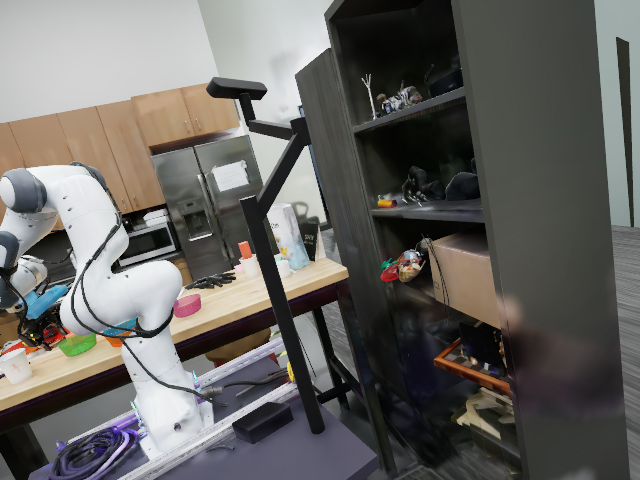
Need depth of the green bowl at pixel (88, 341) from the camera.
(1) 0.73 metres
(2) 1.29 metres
2
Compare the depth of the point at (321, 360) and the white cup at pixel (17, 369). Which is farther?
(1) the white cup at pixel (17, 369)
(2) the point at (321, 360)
2
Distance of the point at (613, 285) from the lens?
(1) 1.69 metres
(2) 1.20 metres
2
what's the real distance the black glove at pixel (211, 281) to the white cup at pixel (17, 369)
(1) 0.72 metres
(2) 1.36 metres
1
